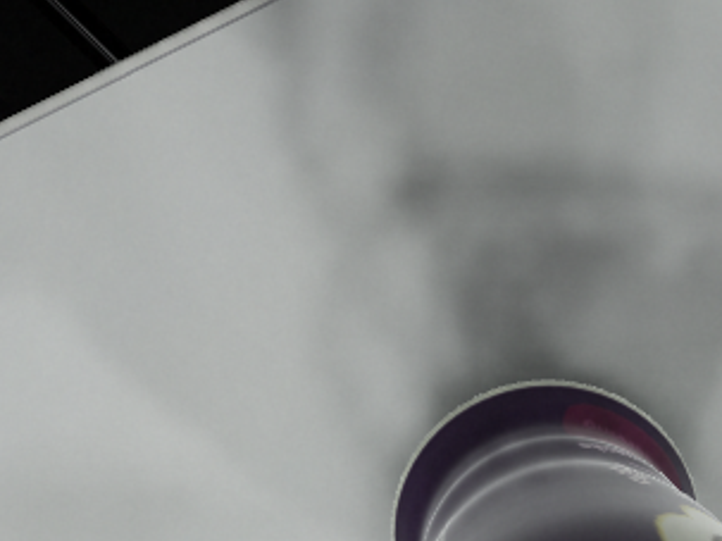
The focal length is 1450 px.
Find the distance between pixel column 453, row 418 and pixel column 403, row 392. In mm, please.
10 mm
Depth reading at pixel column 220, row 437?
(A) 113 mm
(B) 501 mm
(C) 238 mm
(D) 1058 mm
C
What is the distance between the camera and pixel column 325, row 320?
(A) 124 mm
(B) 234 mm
B
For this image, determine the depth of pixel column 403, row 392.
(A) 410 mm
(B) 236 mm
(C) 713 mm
B
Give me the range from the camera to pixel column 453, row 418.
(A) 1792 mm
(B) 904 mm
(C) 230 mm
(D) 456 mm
C
